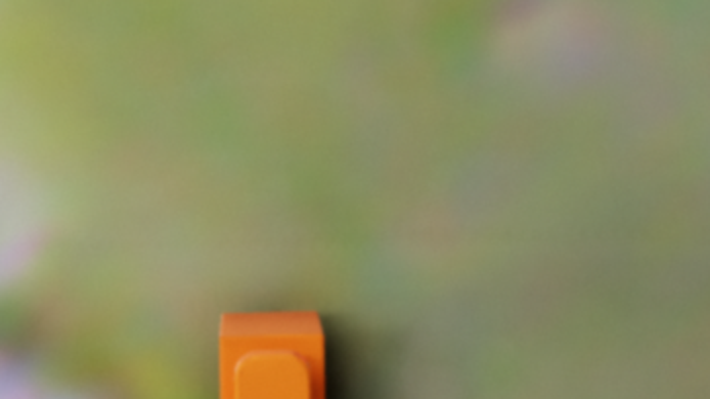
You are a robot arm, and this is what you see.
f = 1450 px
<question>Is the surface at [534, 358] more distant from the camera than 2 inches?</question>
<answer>yes</answer>
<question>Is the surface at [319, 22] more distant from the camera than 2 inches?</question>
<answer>yes</answer>
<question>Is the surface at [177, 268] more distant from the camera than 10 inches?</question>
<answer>no</answer>
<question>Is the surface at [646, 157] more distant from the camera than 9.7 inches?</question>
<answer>no</answer>
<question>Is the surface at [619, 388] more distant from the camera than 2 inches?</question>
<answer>yes</answer>
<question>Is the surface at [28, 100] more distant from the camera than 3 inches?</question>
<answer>yes</answer>
